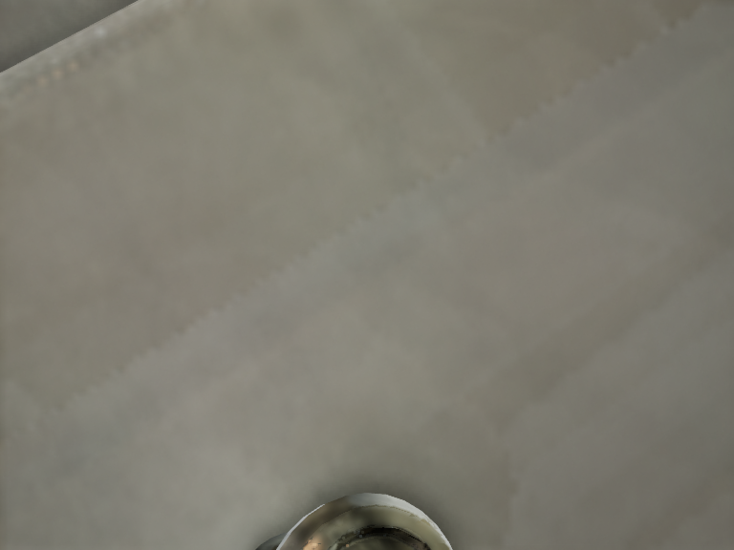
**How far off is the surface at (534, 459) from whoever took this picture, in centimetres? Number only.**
32.2

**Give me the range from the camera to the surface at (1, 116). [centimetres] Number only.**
28.1

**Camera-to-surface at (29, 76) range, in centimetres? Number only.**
28.4

